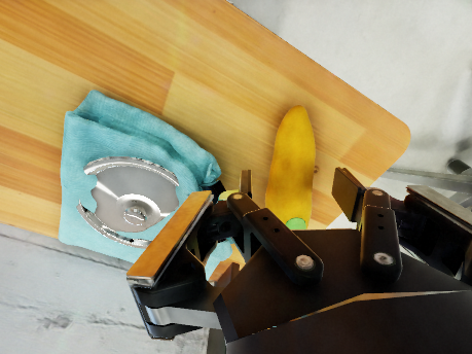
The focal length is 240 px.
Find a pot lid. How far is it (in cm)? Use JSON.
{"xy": [128, 201], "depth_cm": 18.8}
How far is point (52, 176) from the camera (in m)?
0.192
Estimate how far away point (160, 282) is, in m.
0.076
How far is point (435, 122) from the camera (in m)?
0.762
